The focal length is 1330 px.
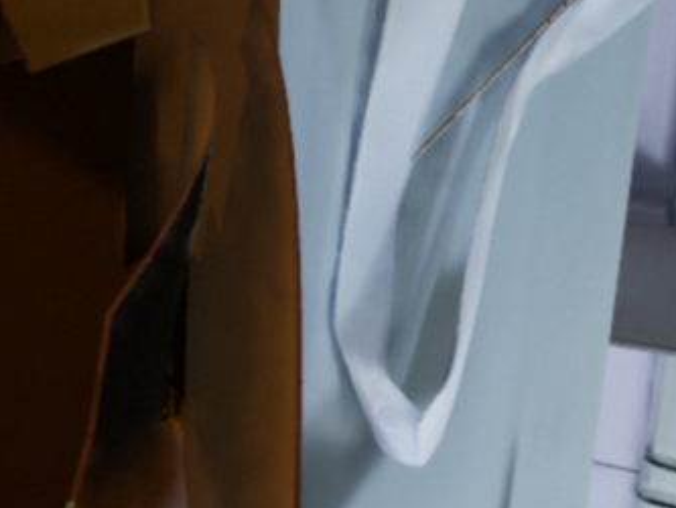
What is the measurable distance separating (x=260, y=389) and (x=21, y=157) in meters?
0.041

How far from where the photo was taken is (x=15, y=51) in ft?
0.512

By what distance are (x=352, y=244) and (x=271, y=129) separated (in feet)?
0.494

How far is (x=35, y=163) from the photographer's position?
160mm

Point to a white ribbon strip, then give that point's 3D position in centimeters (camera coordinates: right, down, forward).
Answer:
(423, 23), at (2.1, -5.6, 32.7)

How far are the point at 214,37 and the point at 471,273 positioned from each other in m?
0.160

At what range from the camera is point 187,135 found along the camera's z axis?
18.5 cm

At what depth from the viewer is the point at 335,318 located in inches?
11.94

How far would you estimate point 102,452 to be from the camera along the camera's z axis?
95mm

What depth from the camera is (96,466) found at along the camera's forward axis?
94 mm

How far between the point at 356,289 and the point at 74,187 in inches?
5.91

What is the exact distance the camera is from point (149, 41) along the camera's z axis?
0.187 metres

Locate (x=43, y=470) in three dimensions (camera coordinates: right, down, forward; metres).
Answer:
(-0.039, 0.029, 0.177)

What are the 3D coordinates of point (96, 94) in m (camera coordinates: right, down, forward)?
(-0.031, -0.021, 0.170)

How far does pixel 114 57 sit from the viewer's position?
0.173m
